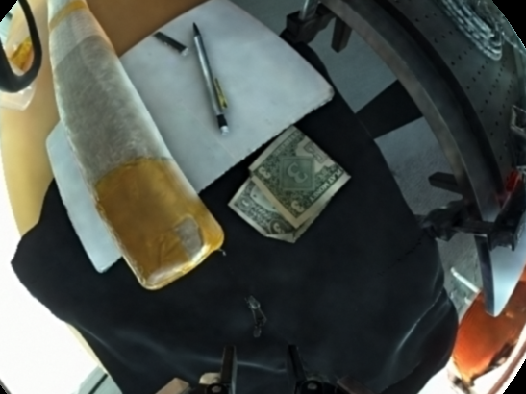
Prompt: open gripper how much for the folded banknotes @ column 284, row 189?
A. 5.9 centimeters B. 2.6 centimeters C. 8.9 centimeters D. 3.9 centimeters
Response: C

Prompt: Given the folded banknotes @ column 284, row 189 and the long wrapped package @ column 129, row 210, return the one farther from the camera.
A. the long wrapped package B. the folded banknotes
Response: B

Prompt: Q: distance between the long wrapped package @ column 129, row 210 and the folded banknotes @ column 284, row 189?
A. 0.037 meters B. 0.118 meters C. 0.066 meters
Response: B

